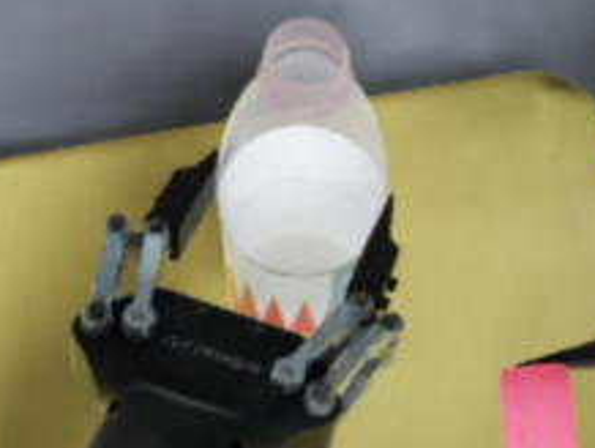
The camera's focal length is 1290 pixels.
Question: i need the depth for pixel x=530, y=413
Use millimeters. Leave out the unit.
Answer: 319

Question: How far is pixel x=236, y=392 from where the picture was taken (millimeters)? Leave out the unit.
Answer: 423

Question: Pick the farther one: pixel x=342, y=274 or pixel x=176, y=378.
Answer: pixel x=342, y=274

